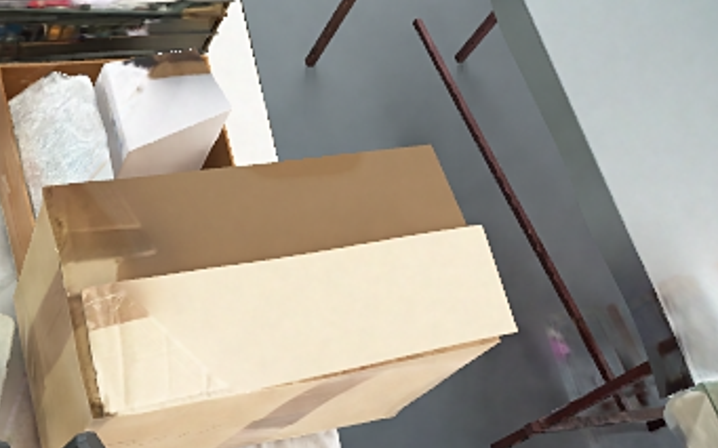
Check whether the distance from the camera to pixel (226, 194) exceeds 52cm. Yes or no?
Yes
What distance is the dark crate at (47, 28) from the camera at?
Somewhere near 116.9cm.
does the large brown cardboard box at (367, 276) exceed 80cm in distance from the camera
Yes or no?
Yes
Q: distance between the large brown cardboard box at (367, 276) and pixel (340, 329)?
They're about 6.8cm apart.
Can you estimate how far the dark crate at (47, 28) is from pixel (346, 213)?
Estimated: 49.1cm.
